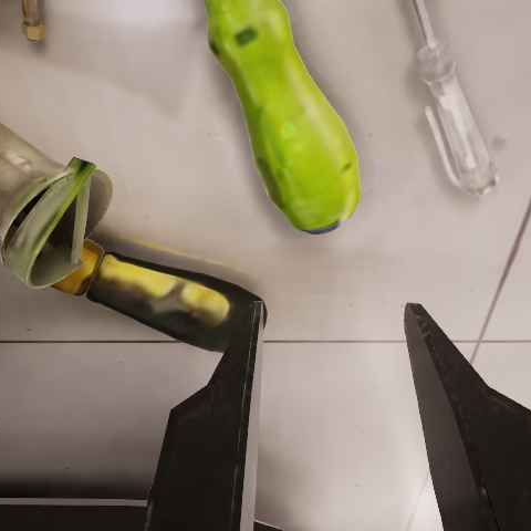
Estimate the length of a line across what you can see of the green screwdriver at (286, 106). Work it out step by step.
Actual size ≈ 3.1 cm
Edges: (245, 124), (321, 92)
Size in the image = √((321 - 245)² + (124 - 92)²) = 82 px
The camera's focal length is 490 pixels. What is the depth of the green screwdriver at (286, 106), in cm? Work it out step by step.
Depth = focal length · actual size / size in the image = 490 · 3.1 / 82 = 18.5 cm
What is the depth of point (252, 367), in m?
0.085
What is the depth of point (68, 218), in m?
0.160
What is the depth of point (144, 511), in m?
0.332
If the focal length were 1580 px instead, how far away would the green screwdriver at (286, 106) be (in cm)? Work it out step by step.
Depth = focal length · actual size / size in the image = 1580 · 3.1 / 82 = 59.7 cm
